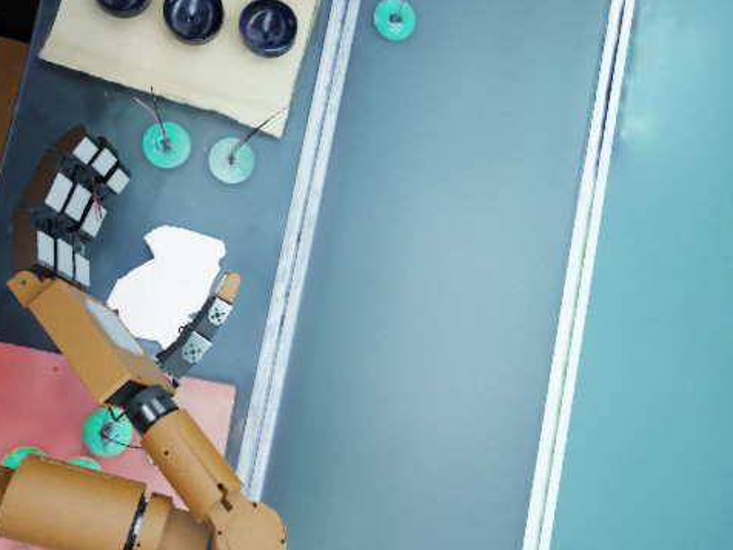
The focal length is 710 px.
Relative to the camera, the green disc at pixel (228, 165) sits at a depth of 91 cm.
The silver conveyor rail at pixel (290, 282) and the point at (390, 241) sit about 15 cm from each other.
From the viewpoint of this photo, the point at (354, 10) is 96 cm away.
The direct distance between the green disc at pixel (228, 165) and the dark round container at pixel (256, 36) works out to 18 cm.
Looking through the camera, the dark round container at pixel (256, 36) is about 92 cm away.
The image puts the silver conveyor rail at pixel (290, 282) at a depth of 92 cm.
